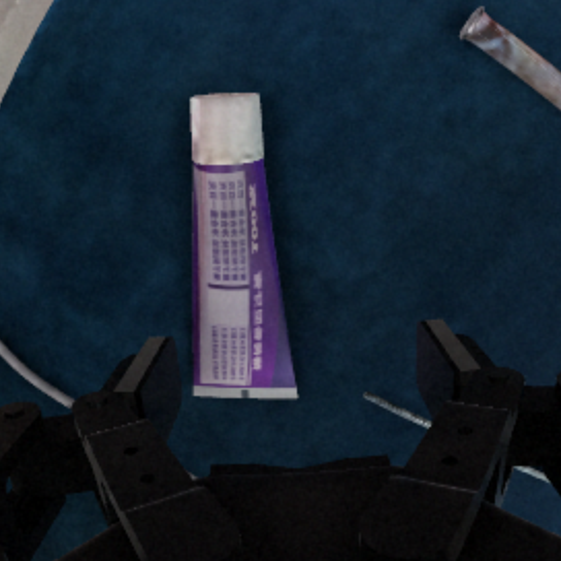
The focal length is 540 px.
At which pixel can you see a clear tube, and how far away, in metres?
[543, 79], 0.216 metres

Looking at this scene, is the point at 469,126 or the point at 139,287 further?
the point at 139,287

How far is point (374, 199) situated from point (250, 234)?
0.065 metres

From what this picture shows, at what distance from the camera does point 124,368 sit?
0.140 metres

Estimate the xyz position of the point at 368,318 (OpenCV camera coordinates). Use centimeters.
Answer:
(4.6, 2.0, 27.8)

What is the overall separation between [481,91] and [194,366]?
203mm

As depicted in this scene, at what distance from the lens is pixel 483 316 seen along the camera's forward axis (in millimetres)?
273

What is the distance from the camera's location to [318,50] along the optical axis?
23.7 cm

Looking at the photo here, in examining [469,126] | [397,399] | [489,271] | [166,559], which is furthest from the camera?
[397,399]

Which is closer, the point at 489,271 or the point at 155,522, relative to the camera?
the point at 155,522

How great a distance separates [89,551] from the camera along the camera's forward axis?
0.068m

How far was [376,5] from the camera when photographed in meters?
0.227

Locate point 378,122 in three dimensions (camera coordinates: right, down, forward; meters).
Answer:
(0.047, -0.075, 0.245)

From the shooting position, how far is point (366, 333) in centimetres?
28.1

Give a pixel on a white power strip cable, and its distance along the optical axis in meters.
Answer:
[36,382], 0.301 meters

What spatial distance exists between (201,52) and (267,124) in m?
0.048

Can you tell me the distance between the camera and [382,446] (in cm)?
30.3

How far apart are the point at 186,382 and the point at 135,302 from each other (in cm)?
5.4

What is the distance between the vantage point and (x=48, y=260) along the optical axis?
0.283 m
